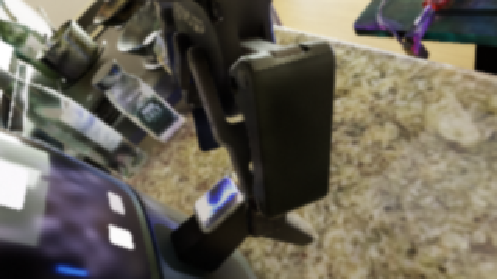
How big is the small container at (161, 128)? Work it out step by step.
True span ≈ 13.6 cm
Edges: (115, 83), (175, 131)
Span in pixels = √((175 - 115)² + (131 - 83)²) = 77 px
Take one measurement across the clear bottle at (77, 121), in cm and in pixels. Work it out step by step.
True span ≈ 6.9 cm
Edges: (64, 144), (85, 109)
Span in pixels = √((85 - 64)² + (144 - 109)²) = 41 px
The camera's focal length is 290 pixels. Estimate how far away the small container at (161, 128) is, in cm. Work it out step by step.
Distance = focal length · true span / span in pixels = 290 · 13.6 / 77 = 51.2 cm
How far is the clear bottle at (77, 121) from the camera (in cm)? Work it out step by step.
Distance = focal length · true span / span in pixels = 290 · 6.9 / 41 = 48.8 cm
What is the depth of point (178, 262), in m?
0.20
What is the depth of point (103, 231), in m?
0.16
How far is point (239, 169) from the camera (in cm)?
12.3
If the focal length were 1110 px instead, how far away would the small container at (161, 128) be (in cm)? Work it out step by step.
Distance = focal length · true span / span in pixels = 1110 · 13.6 / 77 = 196.1 cm
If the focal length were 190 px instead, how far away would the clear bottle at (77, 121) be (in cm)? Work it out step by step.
Distance = focal length · true span / span in pixels = 190 · 6.9 / 41 = 32.0 cm
